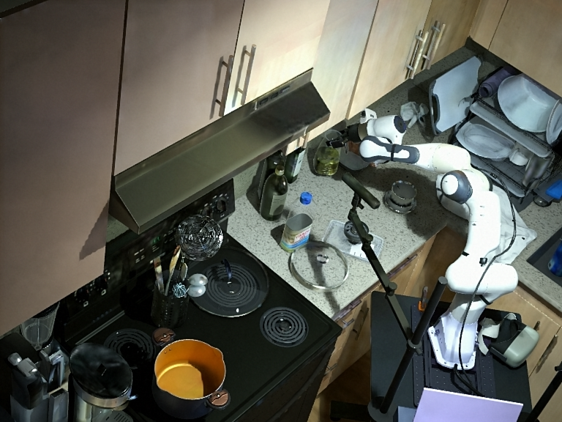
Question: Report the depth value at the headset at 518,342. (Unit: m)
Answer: 3.63 m from the camera.

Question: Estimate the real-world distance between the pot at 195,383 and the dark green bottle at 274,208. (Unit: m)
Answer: I'd say 0.84 m.

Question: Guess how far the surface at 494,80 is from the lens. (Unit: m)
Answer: Close to 4.04 m.

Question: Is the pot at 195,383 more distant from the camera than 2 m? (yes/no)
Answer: Yes

